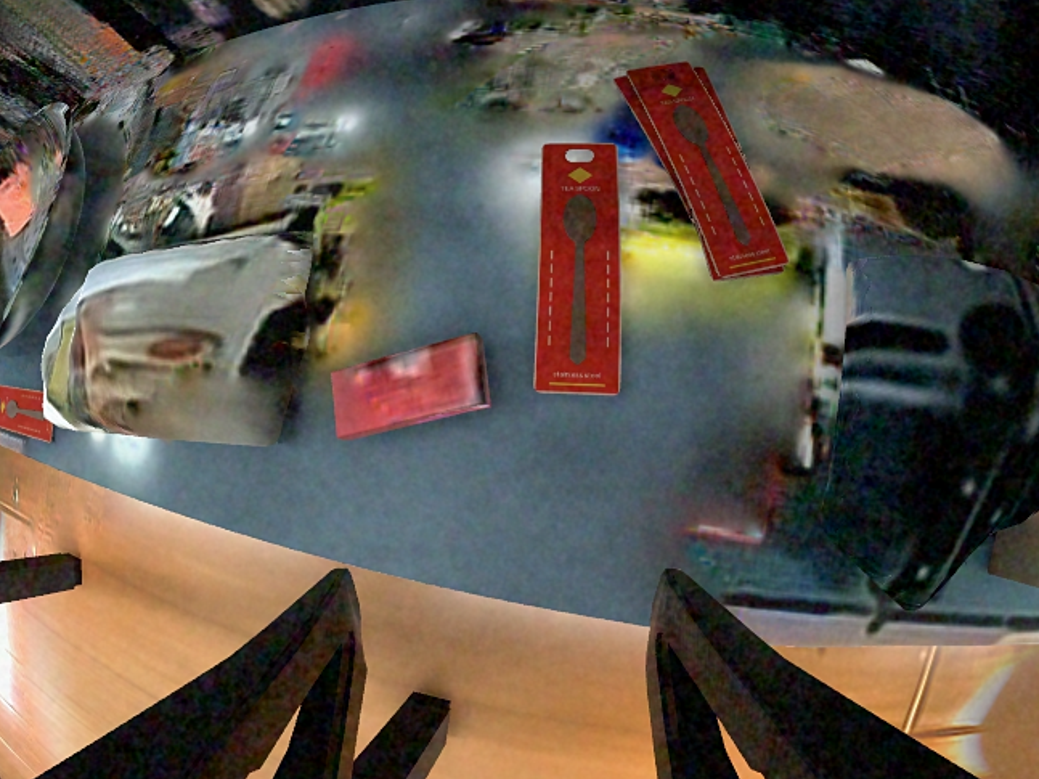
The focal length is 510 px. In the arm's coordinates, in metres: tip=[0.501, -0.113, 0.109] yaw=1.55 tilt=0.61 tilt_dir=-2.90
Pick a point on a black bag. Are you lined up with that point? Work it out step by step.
Black bag: pixel (978, 408)
Spot straight below the gripper: (557, 516)
Offset right in the picture ≈ 0.166 m
Offset up in the picture ≈ 0.045 m
Picture right, in the arm's axes = (cos(yaw), sin(yaw)) = (cos(1.55), sin(1.55)) = (0.021, 1.000)
Picture up, in the arm's axes = (-sin(yaw), cos(yaw)) = (-1.000, 0.021)
Move = offset right × picture right + offset up × picture up = 0.166 × (0.021, 1.000) + 0.045 × (-1.000, 0.021) = (-0.042, 0.167) m
Goal = tip + move = (0.501, -0.113) + (-0.042, 0.167) = (0.459, 0.054) m
Distance to move = √((-0.042)² + 0.167²) = 0.172 m
Lined up (within 0.02 m)? 0.172 ≥ 0.02, so no
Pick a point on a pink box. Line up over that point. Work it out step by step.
Pink box: pixel (432, 368)
Spot straight below the gripper: (557, 516)
Offset right in the picture ≈ -0.061 m
Offset up in the picture ≈ 0.073 m
Picture right, in the arm's axes = (cos(yaw), sin(yaw)) = (cos(1.55), sin(1.55)) = (0.021, 1.000)
Picture up, in the arm's axes = (-sin(yaw), cos(yaw)) = (-1.000, 0.021)
Move = offset right × picture right + offset up × picture up = -0.061 × (0.021, 1.000) + 0.073 × (-1.000, 0.021) = (-0.074, -0.059) m
Goal = tip + move = (0.501, -0.113) + (-0.074, -0.059) = (0.427, -0.172) m
Distance to move = √((-0.074)² + (-0.059)²) = 0.095 m
Lined up before the move (within 0.02 m)? 0.095 ≥ 0.02, so no
